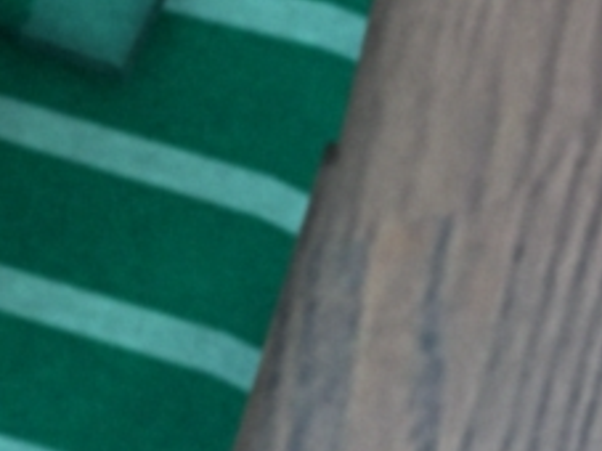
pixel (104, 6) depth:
68.0cm.
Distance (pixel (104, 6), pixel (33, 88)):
1.6cm.
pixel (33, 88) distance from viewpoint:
67.8cm.
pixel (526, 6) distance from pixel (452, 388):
6.1cm.
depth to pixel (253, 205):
67.3cm.
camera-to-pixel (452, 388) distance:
68.0cm.
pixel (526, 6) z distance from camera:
70.0cm.
